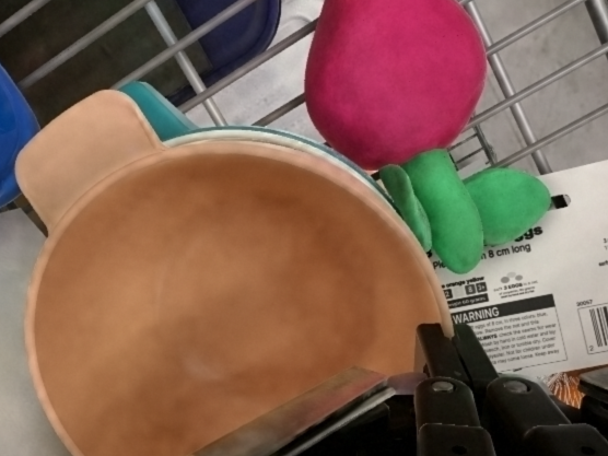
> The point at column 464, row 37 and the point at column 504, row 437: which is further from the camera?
That's the point at column 464, row 37.
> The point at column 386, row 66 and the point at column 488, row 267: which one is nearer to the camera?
Closer: the point at column 386, row 66
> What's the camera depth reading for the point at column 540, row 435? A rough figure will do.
Depth: 10 centimetres.
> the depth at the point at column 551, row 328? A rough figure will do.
About 22 centimetres.
